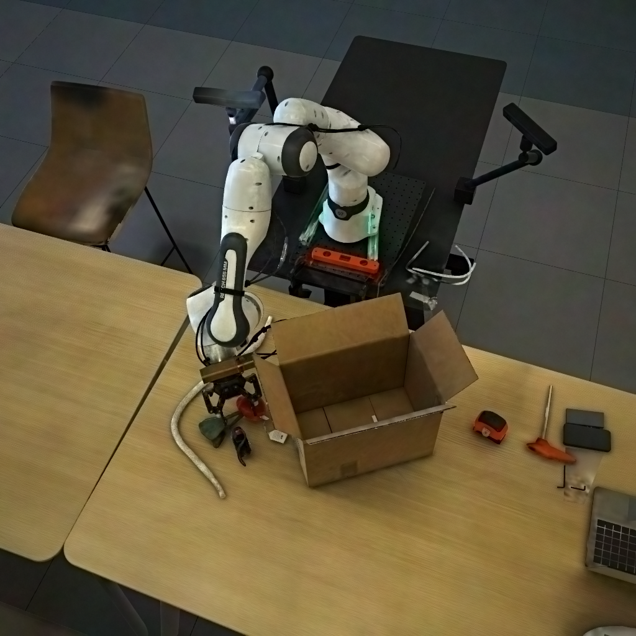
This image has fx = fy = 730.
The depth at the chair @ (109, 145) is 2.83 metres.
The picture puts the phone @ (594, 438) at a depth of 1.85 metres.
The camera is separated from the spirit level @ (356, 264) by 2.13 metres.
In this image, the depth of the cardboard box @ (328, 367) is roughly 1.78 metres.
